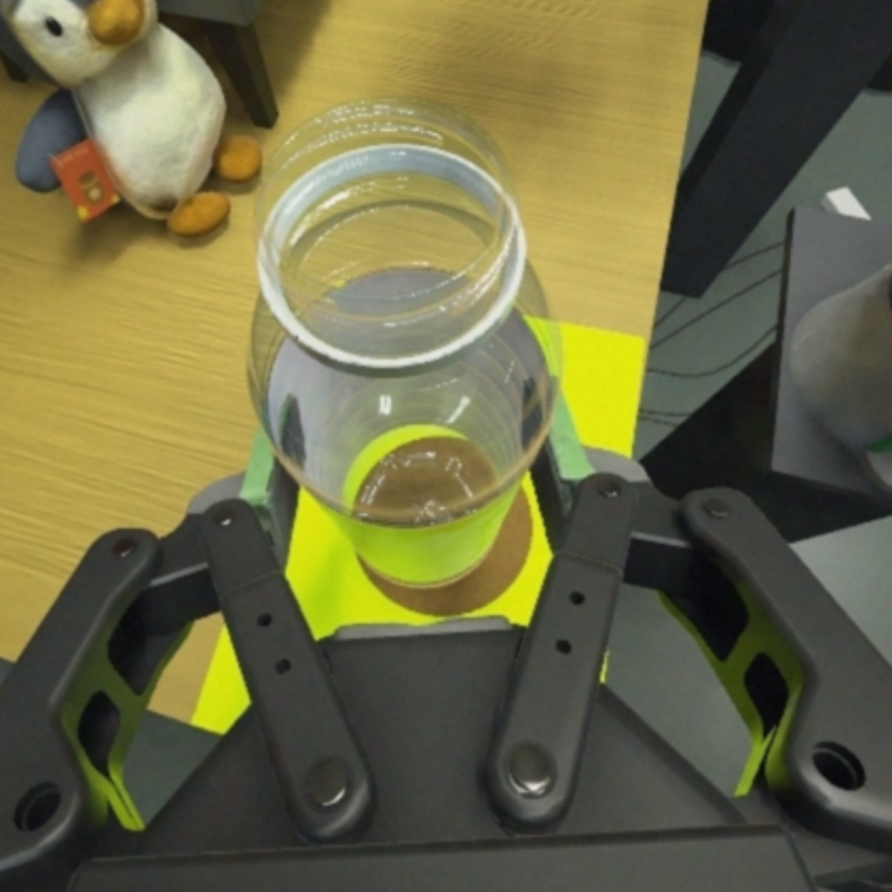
Prompt: Could a parallel gripper set to 24 millimetres close around the clear plastic bottle?
Response: No

Prompt: I'd like the distance from the camera to the clear plastic bottle. (Unit: mm)
Response: Roughly 94 millimetres

